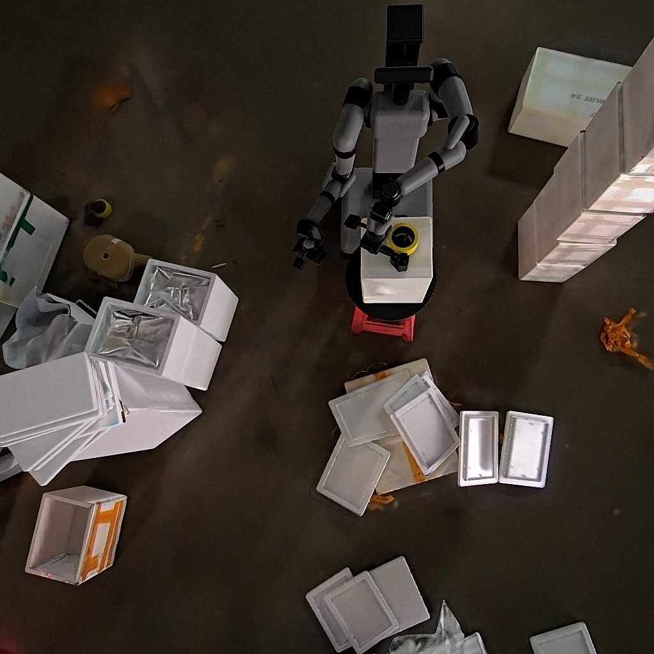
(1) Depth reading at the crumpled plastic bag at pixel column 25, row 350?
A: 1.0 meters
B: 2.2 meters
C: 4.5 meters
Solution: B
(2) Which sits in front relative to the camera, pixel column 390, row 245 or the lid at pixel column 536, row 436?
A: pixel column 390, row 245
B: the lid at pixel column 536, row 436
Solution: A
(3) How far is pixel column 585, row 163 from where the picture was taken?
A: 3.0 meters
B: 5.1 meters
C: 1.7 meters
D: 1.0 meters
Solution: C
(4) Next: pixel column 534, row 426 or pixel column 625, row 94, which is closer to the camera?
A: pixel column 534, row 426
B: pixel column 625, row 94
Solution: B
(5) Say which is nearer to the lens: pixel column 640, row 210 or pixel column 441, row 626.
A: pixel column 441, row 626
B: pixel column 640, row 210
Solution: B
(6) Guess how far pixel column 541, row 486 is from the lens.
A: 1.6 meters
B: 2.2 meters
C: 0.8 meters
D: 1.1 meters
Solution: B
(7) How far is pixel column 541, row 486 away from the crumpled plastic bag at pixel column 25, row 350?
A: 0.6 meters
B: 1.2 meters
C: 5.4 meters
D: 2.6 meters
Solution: D
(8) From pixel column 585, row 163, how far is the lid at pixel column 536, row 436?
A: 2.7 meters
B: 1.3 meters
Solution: B
